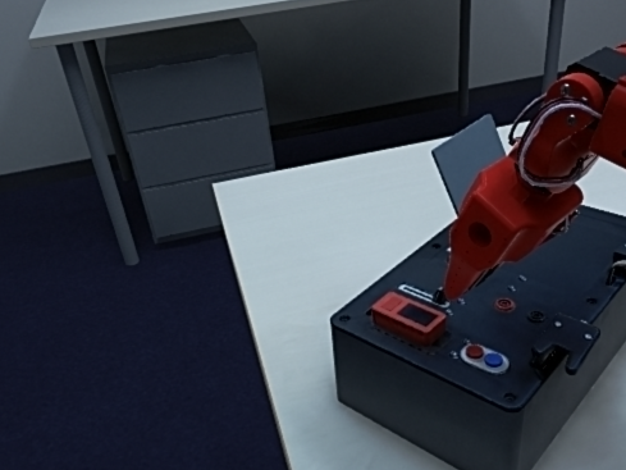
am i right that the point at (99, 283) is further from camera than the point at (242, 393)
Answer: yep
am i right that the point at (470, 135) is further from camera than the point at (177, 291)
Answer: nope
am i right that the point at (103, 178) is further from camera than the point at (18, 446)
Answer: yep
Let me check the distance from the point at (103, 178) to the point at (242, 393). (in meters)
Answer: 0.81 m
Please determine how far apart the point at (177, 291) and the point at (99, 283) are. (in meters)
Answer: 0.27 m
So is the point at (172, 418) further from the camera than 1.1 m, would you say?
Answer: yep
